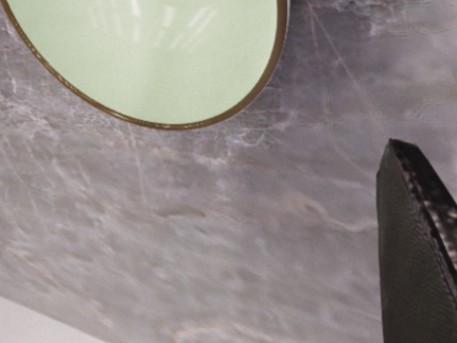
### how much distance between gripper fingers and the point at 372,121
17.3cm

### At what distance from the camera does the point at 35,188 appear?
42.7cm

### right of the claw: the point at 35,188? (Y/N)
N

